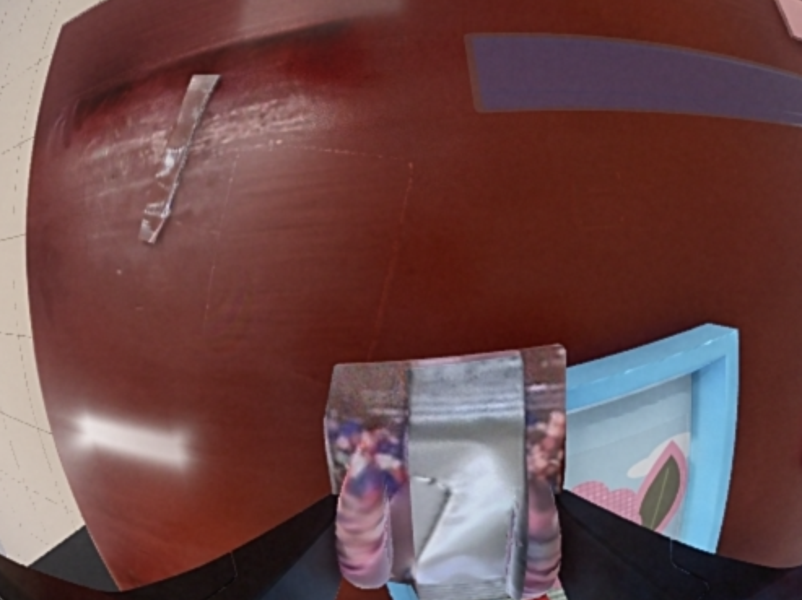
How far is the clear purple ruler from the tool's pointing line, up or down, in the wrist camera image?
Up: 12.8 cm

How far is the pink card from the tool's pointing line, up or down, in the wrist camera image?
Up: 20.3 cm

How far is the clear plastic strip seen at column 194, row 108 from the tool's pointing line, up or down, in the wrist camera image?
Up: 11.7 cm

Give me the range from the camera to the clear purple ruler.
12.1 cm

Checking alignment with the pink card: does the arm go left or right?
Right

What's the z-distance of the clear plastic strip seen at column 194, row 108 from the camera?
12.1 cm

